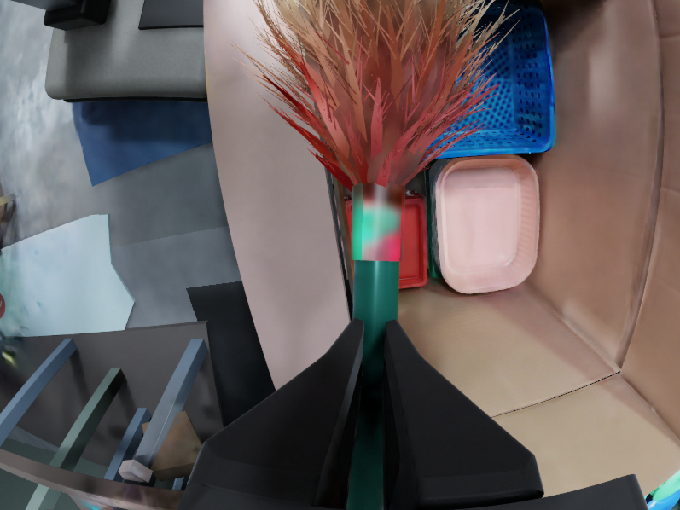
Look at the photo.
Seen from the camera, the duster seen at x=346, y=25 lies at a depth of 8.5 centimeters.
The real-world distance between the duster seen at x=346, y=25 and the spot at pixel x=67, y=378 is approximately 158.4 centimeters.
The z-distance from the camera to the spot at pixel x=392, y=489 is 7.8 centimeters.
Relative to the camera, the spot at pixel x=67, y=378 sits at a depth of 102.5 centimeters.
